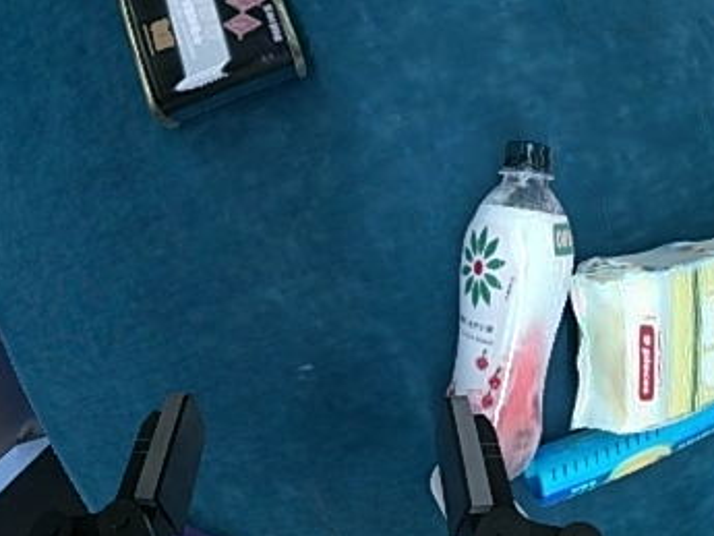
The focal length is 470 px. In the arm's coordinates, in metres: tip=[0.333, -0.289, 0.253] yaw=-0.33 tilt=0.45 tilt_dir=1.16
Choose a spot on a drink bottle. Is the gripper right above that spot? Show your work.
Drink bottle: at (510, 344)
Spot straight below the gripper: (323, 298)
Offset right in the image ≈ 0.104 m
Offset up in the image ≈ -0.015 m
Image right, in the arm's axes = (cos(yaw), sin(yaw)) = (cos(-0.33), sin(-0.33)) = (0.946, -0.324)
Image up, in the arm's axes = (-sin(yaw), cos(yaw)) = (0.324, 0.946)
Move = offset right · image right + offset up · image up = 0.104 · (0.946, -0.324) + (-0.015) · (0.324, 0.946) = (0.094, -0.048) m
Goal = tip + move = (0.333, -0.289) + (0.094, -0.048) = (0.427, -0.337) m
Distance to move = √(0.094² + (-0.048)²) = 0.106 m
Lined up (within 0.02 m)? 0.106 ≥ 0.02, so no
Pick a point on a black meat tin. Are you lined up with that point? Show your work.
Black meat tin: at (241, 19)
Spot straight below the gripper: (323, 298)
Offset right in the image ≈ -0.044 m
Offset up in the image ≈ 0.166 m
Image right, in the arm's axes = (cos(yaw), sin(yaw)) = (cos(-0.33), sin(-0.33)) = (0.946, -0.324)
Image up, in the arm's axes = (-sin(yaw), cos(yaw)) = (0.324, 0.946)
Move = offset right · image right + offset up · image up = -0.044 · (0.946, -0.324) + 0.166 · (0.324, 0.946) = (0.012, 0.171) m
Goal = tip + move = (0.333, -0.289) + (0.012, 0.171) = (0.345, -0.118) m
Distance to move = √(0.012² + 0.171²) = 0.171 m
Lined up (within 0.02 m)? 0.171 ≥ 0.02, so no
